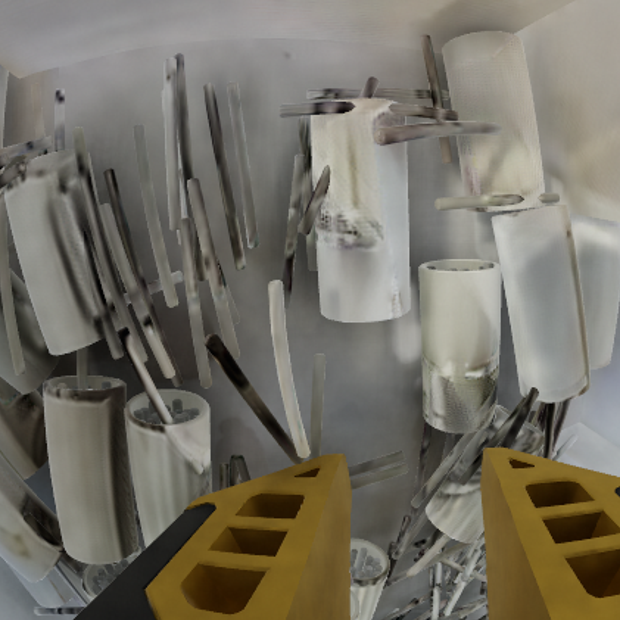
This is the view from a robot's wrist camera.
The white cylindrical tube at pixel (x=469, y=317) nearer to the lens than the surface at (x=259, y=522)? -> No
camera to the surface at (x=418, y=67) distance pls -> Approximately 9.3 cm
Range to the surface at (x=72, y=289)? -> Approximately 7.3 cm
